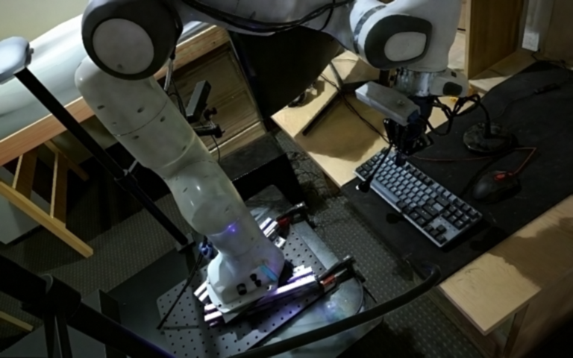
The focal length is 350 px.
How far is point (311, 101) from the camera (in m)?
1.454
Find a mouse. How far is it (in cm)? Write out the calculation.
Position in the image: (495, 186)
Edges: (474, 199), (510, 173)
Size in the image = √((510 - 474)² + (199 - 173)²) = 44 px
True size ≈ 11.7 cm
Depth = focal length · true size / size in the image = 350 · 11.7 / 44 = 93.1 cm
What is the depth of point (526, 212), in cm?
83.6
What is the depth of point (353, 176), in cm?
109.7
